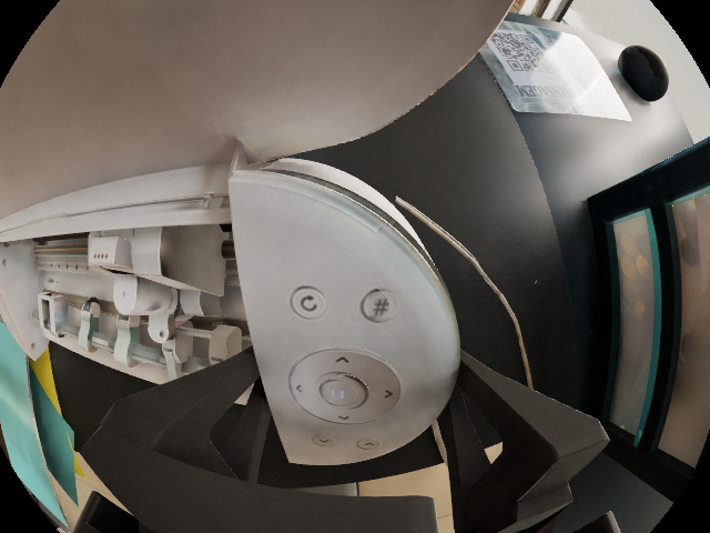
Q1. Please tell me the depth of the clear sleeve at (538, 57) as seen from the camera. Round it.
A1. Approximately 19 cm

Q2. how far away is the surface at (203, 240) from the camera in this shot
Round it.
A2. Approximately 11 cm

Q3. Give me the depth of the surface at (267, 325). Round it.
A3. Approximately 8 cm

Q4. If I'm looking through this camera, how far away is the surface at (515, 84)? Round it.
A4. Approximately 19 cm

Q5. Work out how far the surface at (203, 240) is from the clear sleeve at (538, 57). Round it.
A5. Approximately 37 cm

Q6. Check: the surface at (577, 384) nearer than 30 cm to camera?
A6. Yes

